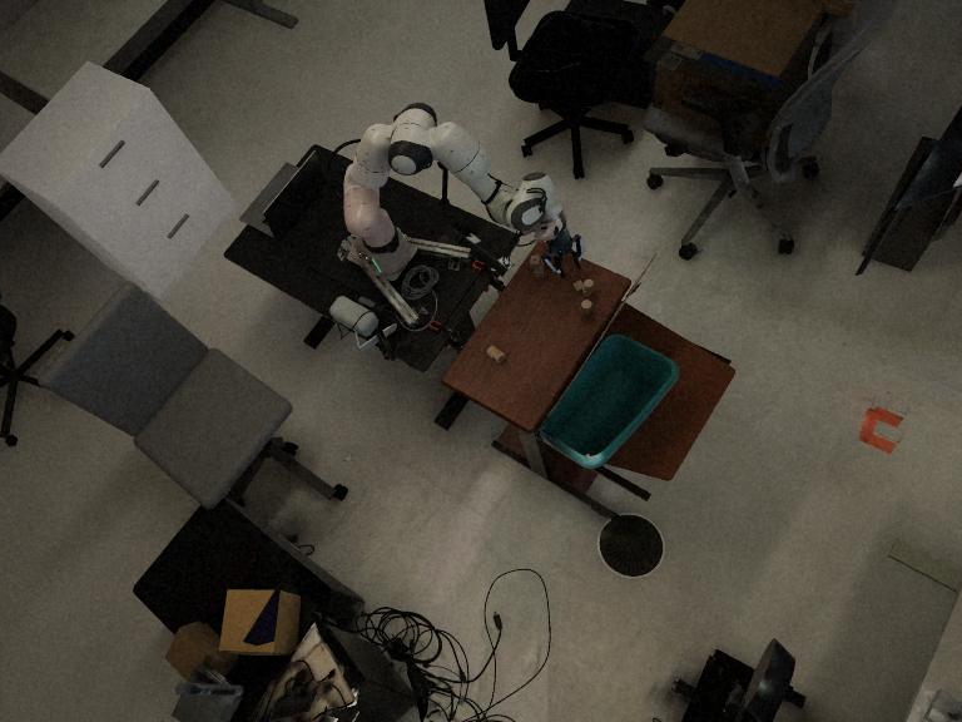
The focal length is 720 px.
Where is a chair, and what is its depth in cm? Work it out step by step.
Location: (159, 394)
Edges: (164, 472), (244, 368)
Apparent span = sqrt((244 - 164)**2 + (472 - 368)**2) = 131 px
Real span ~ 49.4 cm
Depth = focal length * real span / apparent span = 720 * 49.4 / 131 = 271.5 cm
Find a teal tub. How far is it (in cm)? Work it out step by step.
Location: (590, 419)
Edges: (565, 454), (649, 348)
Apparent span = sqrt((649 - 565)**2 + (454 - 348)**2) = 135 px
Real span ~ 41.2 cm
Depth = focal length * real span / apparent span = 720 * 41.2 / 135 = 219.7 cm
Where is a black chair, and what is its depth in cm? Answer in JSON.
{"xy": [631, 33], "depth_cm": 306.1}
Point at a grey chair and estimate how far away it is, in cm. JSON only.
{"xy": [812, 112], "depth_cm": 240.7}
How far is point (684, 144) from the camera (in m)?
2.756
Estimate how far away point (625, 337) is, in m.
2.198
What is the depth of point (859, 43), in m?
2.073
